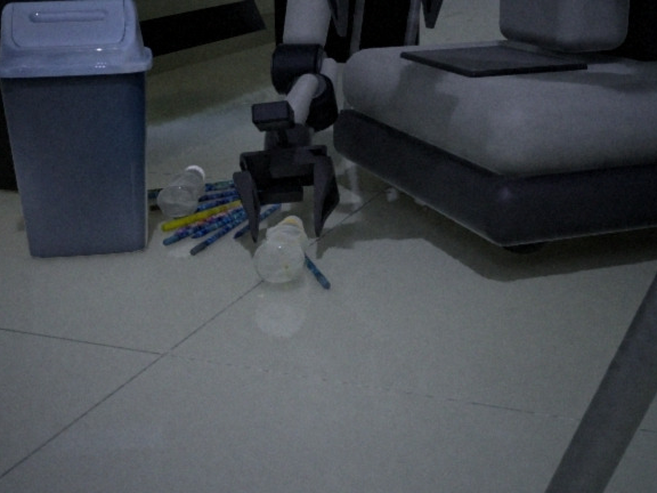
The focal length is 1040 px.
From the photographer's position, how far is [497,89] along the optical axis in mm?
1080

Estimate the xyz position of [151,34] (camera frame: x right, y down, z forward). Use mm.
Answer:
(-388, -463, 2263)

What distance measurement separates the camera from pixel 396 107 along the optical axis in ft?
4.12

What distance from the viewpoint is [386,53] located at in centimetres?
136.6

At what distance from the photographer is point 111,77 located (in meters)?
1.13

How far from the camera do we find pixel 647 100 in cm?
107.9

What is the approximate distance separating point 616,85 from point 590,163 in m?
0.09

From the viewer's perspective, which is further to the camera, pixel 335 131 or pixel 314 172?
pixel 335 131

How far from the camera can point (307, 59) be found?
1.27 metres

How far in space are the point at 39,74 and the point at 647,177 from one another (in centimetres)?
65.5

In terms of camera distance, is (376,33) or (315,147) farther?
(376,33)

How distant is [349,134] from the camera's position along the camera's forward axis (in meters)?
1.40

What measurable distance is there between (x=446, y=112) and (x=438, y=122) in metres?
0.02

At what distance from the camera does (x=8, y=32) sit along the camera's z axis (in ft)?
3.70

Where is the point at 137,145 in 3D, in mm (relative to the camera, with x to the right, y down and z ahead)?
(-216, -114, 1169)

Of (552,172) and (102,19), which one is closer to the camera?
(552,172)

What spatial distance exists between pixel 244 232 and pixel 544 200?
385 millimetres
